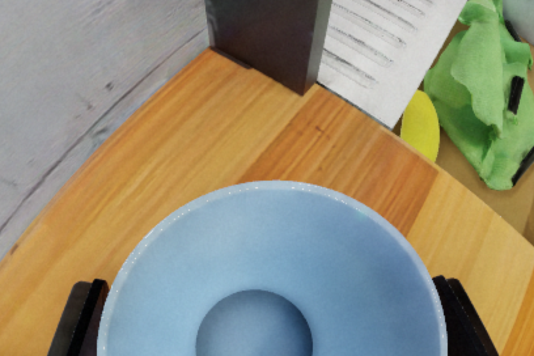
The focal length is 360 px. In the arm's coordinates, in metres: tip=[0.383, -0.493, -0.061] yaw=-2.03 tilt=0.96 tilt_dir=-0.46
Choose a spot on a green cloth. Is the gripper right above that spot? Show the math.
Green cloth: pixel (475, 94)
Spot straight below the gripper: (264, 290)
Error right in the picture ≈ 0.154 m
Error up in the picture ≈ 0.129 m
Picture right, in the arm's axes = (cos(yaw), sin(yaw)) = (cos(-2.03), sin(-2.03)) = (-0.443, -0.896)
Picture up, in the arm's axes = (-sin(yaw), cos(yaw)) = (0.896, -0.443)
Move = error right × picture right + error up × picture up = 0.154 × (-0.443, -0.896) + 0.129 × (0.896, -0.443) = (0.047, -0.195) m
Target = tip + move = (0.383, -0.493) + (0.047, -0.195) = (0.430, -0.688) m
Distance to move = √(0.047² + (-0.195)²) = 0.201 m
Lined up (within 0.02 m)? 0.201 ≥ 0.02, so no
